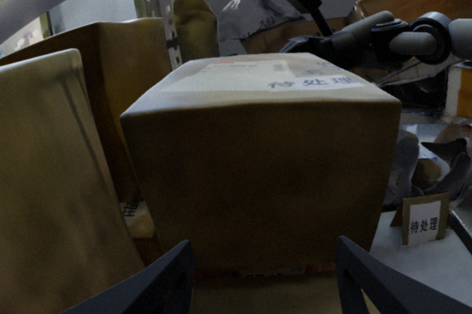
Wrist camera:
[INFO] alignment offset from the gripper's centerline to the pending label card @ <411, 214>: right by 27.1 cm / down by 16.6 cm
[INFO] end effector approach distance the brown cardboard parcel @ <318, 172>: 3.2 cm
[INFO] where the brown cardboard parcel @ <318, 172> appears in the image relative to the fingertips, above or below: above
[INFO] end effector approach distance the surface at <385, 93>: 4.7 cm
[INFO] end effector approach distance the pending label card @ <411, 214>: 25.5 cm
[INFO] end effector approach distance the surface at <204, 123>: 2.4 cm
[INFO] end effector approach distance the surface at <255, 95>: 4.1 cm
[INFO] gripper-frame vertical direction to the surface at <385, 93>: up
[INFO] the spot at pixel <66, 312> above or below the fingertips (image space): below
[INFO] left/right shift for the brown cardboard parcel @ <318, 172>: right by 2.8 cm
